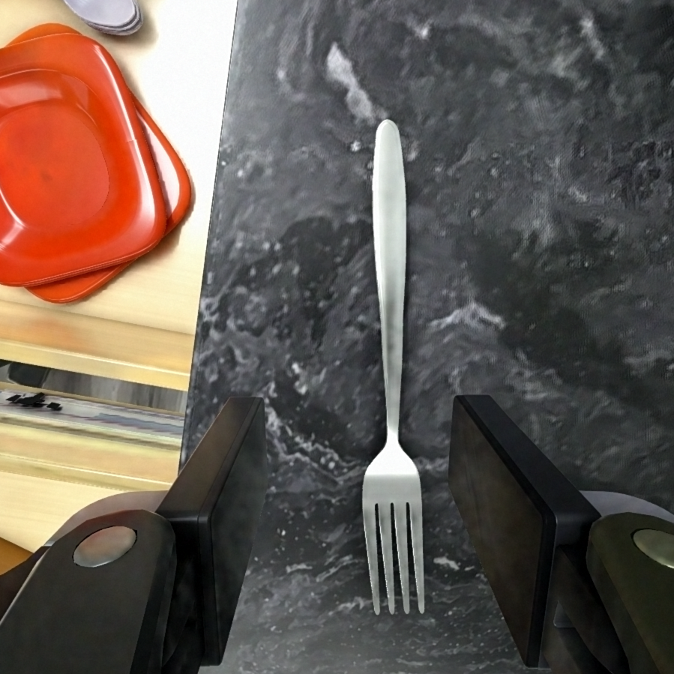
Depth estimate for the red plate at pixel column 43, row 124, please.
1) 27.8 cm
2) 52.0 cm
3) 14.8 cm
1
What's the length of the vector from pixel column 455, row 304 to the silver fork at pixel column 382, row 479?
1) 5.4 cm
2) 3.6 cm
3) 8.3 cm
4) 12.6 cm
3
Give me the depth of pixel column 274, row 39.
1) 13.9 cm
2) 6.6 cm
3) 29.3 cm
1
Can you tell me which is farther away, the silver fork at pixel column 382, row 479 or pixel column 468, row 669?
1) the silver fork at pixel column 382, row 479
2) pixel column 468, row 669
2
